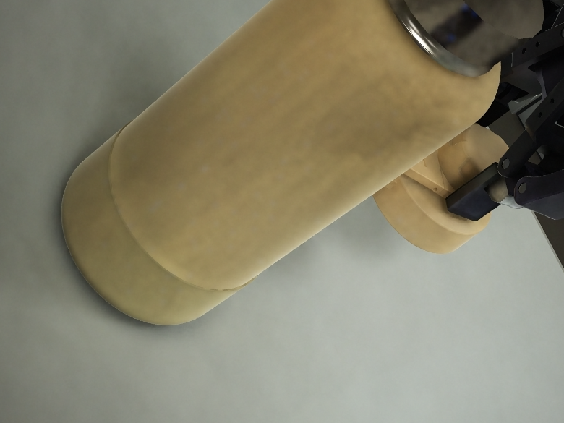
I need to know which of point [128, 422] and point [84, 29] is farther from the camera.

point [84, 29]

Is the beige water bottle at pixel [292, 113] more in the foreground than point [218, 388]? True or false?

true

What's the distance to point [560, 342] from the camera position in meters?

approximately 0.904 m

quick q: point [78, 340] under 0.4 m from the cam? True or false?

false

